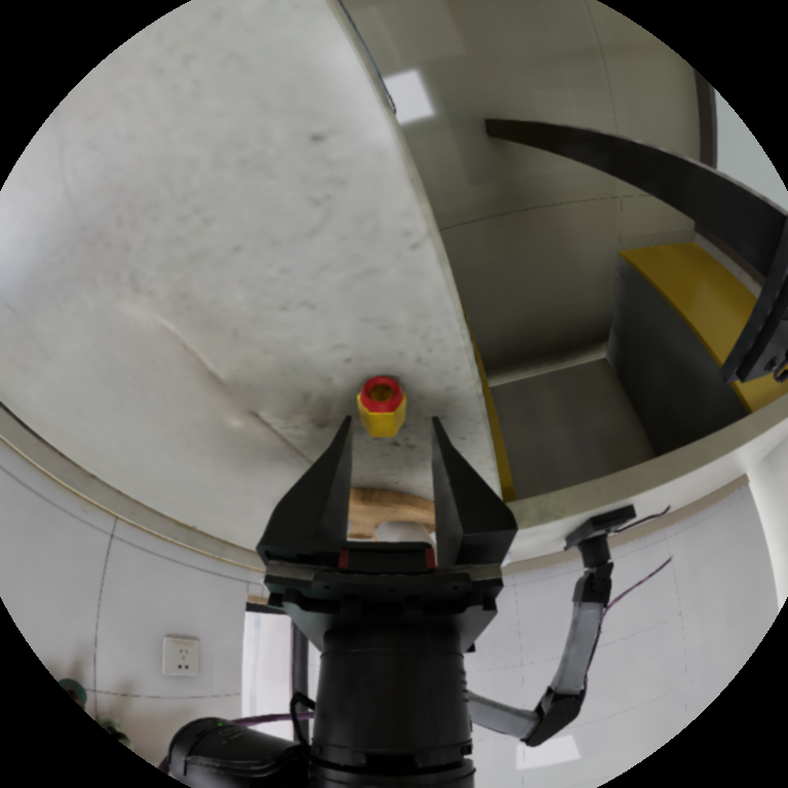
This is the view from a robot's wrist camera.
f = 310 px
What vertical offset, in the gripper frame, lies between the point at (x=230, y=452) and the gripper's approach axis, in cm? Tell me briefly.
A correction of 4.7 cm down.
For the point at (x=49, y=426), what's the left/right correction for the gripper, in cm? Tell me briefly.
Maybe 43.4 cm to the left.
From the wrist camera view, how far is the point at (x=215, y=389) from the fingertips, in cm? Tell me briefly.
About 10.9 cm.
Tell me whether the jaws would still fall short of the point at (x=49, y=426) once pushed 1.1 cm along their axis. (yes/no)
Yes.
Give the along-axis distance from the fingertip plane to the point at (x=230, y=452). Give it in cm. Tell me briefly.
Approximately 3.4 cm.
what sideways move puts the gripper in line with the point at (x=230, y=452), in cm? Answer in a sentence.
My estimate is 13.3 cm to the left.
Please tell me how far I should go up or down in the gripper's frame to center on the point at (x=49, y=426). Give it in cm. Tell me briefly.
Estimate: 3.2 cm down.
